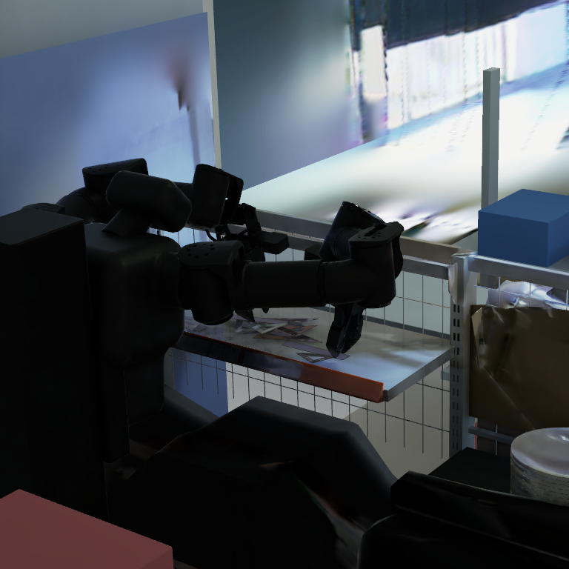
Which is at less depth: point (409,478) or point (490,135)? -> Point (409,478).
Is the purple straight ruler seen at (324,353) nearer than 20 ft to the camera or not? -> Yes.
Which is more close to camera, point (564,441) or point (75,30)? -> Point (564,441).
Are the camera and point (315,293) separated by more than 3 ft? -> Yes.
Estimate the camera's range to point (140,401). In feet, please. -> 8.8 ft.
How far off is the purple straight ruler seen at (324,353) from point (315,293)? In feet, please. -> 1.8 ft.
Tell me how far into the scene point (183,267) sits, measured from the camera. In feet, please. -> 8.3 ft.
